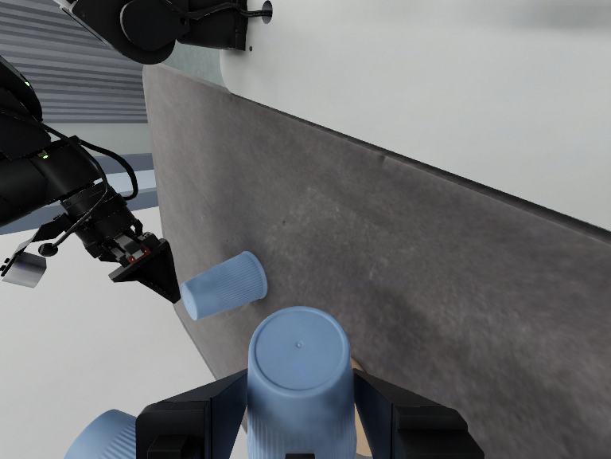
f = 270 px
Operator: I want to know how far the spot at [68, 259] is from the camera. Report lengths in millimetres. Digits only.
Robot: 1085
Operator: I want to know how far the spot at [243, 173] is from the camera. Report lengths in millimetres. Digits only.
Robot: 387
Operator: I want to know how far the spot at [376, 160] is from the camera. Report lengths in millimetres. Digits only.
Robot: 228
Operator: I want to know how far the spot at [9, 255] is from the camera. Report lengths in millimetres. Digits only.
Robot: 1052
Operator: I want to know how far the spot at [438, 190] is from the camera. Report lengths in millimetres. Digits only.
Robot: 197
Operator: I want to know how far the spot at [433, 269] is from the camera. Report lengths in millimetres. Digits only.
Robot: 215
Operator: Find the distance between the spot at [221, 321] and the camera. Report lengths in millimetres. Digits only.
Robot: 621
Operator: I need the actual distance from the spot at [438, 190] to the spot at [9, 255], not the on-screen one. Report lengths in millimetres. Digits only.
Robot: 1523
